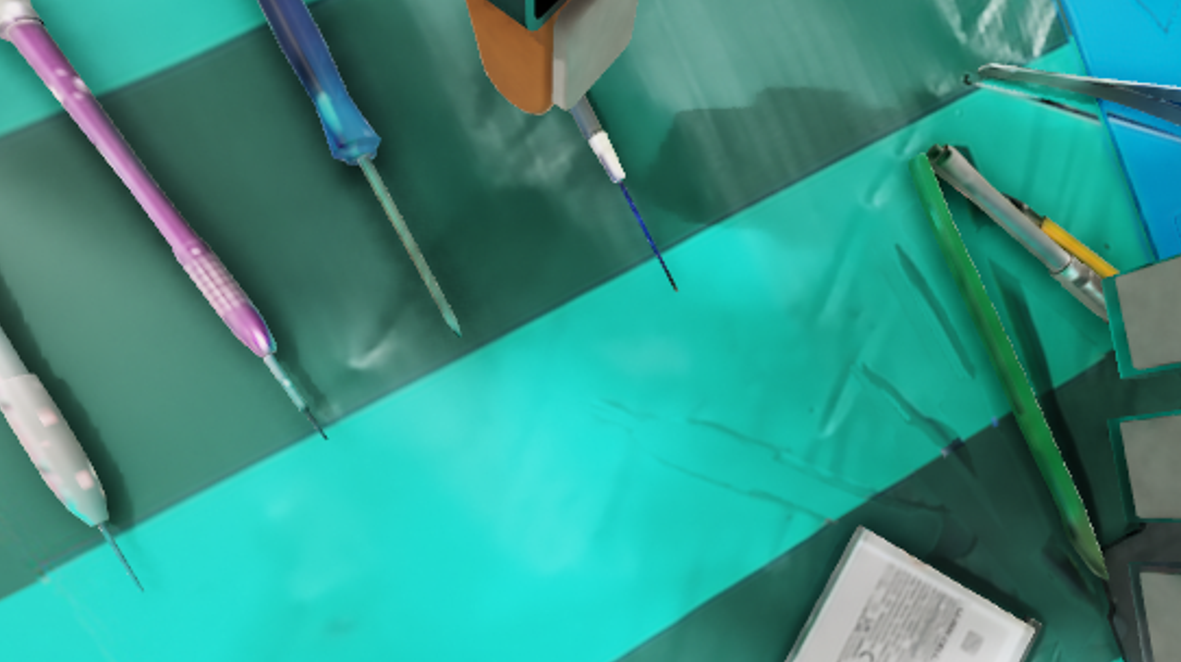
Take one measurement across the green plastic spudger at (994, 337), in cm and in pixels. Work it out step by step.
Real span ≈ 14.1 cm
Edges: (914, 156), (1100, 576)
Span in pixels = √((1100 - 914)² + (576 - 156)²) = 459 px
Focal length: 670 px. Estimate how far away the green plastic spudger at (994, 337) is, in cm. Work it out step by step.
Distance from the camera = focal length · real span / span in pixels = 670 · 14.1 / 459 = 20.6 cm
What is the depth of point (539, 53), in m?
0.112
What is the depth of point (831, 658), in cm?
18.9
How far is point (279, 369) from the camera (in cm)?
15.7
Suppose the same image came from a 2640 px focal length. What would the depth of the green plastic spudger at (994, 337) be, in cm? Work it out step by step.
Distance from the camera = focal length · real span / span in pixels = 2640 · 14.1 / 459 = 81.1 cm
